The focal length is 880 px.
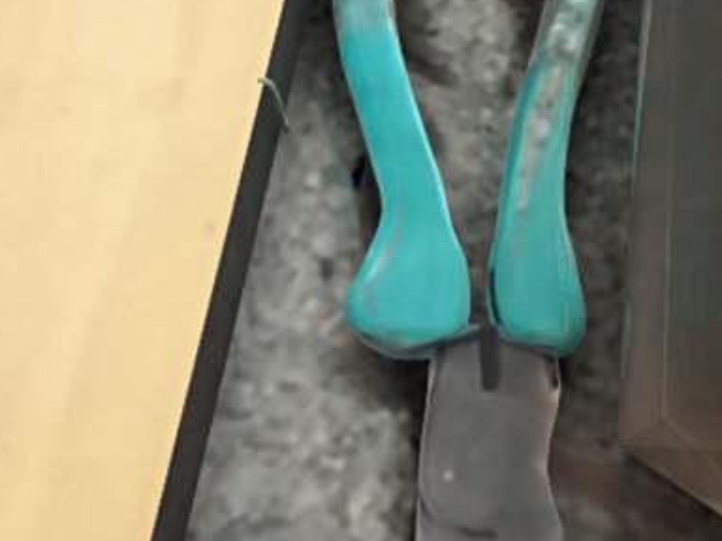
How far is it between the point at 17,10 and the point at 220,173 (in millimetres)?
42

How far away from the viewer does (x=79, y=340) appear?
0.126 m

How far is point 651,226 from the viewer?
0.424 feet

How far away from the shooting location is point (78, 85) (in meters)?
0.139

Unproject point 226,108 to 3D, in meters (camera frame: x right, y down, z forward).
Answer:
(-0.020, -0.024, 0.137)

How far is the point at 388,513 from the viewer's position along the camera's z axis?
134 mm

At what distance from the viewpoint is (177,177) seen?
0.134 meters

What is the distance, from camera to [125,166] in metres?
0.135

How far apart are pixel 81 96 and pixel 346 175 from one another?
0.140ft

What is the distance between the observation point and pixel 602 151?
0.152 meters

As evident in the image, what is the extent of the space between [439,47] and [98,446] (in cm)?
8.9

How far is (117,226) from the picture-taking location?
132mm

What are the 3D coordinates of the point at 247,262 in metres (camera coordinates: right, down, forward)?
(-0.018, -0.001, 0.146)

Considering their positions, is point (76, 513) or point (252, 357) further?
point (252, 357)

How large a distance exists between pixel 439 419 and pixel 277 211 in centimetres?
4.8

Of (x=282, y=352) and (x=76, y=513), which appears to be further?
(x=282, y=352)
